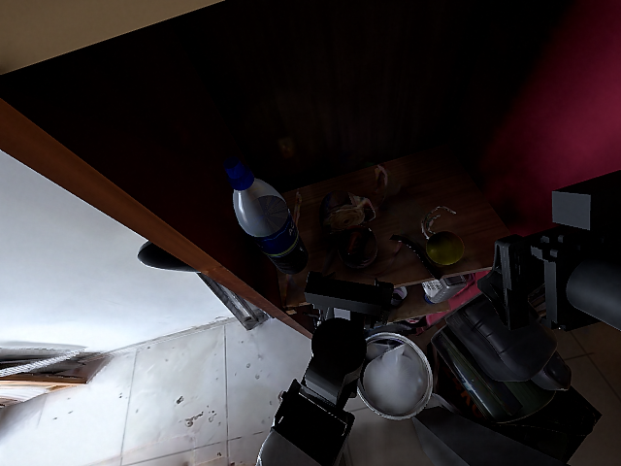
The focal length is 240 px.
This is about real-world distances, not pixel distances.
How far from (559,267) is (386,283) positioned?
0.177m

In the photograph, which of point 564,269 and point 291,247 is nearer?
point 564,269

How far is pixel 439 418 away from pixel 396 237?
88.7 cm

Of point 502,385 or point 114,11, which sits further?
point 502,385

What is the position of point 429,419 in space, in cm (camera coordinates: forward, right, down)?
(96.3, 46.9, 73.8)

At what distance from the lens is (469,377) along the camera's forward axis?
894 millimetres

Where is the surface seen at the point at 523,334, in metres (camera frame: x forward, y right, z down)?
(0.737, 0.644, 0.307)

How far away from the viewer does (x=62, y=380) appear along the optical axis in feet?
4.737

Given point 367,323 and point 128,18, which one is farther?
point 367,323

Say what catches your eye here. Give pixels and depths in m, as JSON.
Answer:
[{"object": "soda bottle", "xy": [269, 235], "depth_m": 0.357}, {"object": "white bin liner", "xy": [408, 380], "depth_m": 0.922}, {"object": "dark strap", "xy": [409, 245], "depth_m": 0.495}]

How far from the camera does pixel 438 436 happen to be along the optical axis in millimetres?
744

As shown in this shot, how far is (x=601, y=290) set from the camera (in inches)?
7.43

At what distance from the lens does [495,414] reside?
2.735 feet

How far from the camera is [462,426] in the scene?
2.550 feet

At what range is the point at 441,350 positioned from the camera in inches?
38.88

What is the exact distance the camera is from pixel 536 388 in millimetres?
796

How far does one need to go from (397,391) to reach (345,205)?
0.833 meters

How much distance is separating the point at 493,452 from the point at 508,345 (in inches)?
12.06
